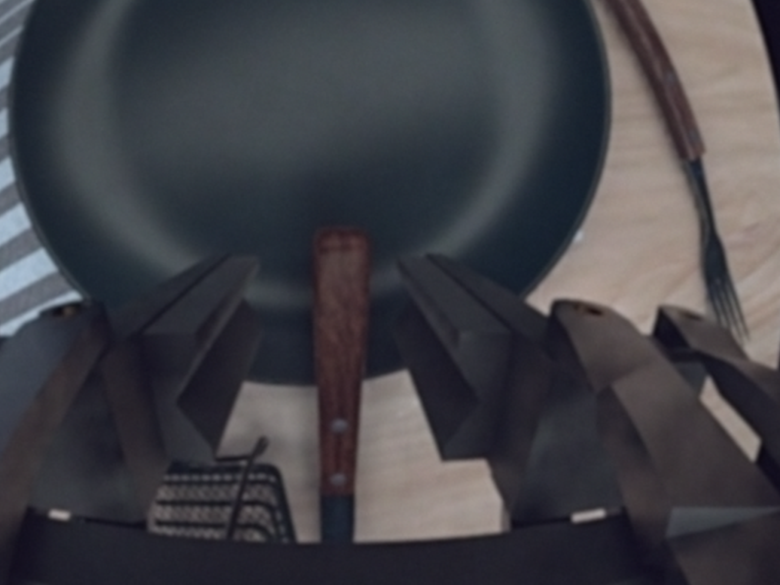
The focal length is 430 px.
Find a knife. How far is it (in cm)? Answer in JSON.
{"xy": [343, 319], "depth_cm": 11.5}
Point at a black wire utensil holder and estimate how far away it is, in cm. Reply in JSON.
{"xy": [234, 514], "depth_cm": 12.4}
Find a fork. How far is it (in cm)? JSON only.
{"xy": [672, 101], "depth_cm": 11.4}
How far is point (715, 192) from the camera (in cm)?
13.6
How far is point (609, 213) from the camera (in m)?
0.144
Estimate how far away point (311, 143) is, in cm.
12.9
